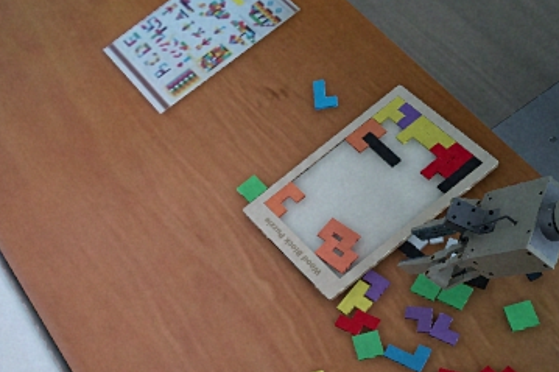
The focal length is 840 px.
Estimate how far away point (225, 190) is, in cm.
111.2
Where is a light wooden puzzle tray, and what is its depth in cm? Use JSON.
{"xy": [372, 190], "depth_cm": 104.7}
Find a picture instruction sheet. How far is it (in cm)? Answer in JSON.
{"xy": [198, 39], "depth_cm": 123.1}
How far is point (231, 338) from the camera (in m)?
1.020
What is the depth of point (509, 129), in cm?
153.0
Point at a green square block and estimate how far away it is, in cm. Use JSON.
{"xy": [517, 319], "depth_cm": 93.1}
